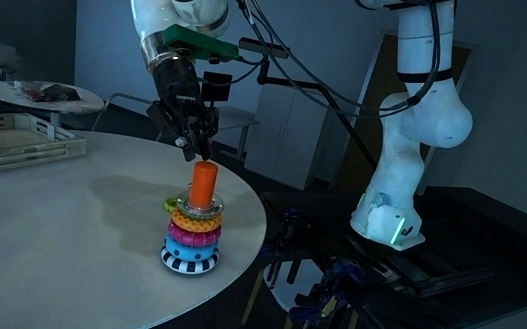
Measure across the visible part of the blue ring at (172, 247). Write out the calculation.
True size ≈ 9.0 cm
Opposite edges: (164, 243), (215, 252)
Size in the image = √((215 - 164)² + (252 - 243)²) = 52 px
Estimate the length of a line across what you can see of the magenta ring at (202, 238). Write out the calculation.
True size ≈ 9.1 cm
Opposite edges: (168, 230), (219, 237)
Size in the image = √((219 - 168)² + (237 - 230)²) = 51 px
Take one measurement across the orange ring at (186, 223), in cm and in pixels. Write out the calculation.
True size ≈ 8.2 cm
Opposite edges: (172, 217), (219, 225)
Size in the image = √((219 - 172)² + (225 - 217)²) = 48 px
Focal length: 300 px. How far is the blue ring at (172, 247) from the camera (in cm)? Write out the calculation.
Depth = focal length · true size / size in the image = 300 · 9.0 / 52 = 51.9 cm
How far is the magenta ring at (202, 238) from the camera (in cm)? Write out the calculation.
Depth = focal length · true size / size in the image = 300 · 9.1 / 51 = 53.5 cm
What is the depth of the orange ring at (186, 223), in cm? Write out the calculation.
Depth = focal length · true size / size in the image = 300 · 8.2 / 48 = 51.2 cm
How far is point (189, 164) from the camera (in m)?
1.03
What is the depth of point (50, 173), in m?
0.76
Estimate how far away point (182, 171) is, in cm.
95.8
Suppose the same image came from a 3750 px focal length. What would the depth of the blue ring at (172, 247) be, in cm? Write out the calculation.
Depth = focal length · true size / size in the image = 3750 · 9.0 / 52 = 649.0 cm
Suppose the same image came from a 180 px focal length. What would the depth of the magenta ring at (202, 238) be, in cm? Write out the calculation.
Depth = focal length · true size / size in the image = 180 · 9.1 / 51 = 32.1 cm
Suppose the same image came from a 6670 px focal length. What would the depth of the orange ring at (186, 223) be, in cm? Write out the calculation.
Depth = focal length · true size / size in the image = 6670 · 8.2 / 48 = 1139.5 cm
